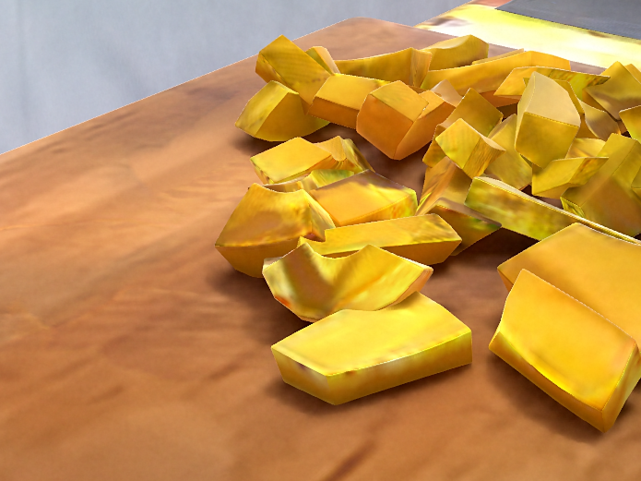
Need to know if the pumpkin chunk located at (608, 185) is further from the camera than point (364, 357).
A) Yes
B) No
A)

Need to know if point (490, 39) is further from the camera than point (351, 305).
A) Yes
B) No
A)

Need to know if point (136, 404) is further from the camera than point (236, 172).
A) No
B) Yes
A)

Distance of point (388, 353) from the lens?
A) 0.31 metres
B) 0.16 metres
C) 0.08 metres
A)

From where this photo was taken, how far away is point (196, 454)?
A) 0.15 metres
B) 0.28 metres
B)

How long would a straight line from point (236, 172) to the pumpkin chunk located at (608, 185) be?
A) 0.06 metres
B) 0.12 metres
B)

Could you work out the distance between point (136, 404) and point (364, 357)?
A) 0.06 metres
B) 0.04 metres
A)

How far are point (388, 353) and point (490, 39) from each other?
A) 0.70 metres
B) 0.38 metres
B)

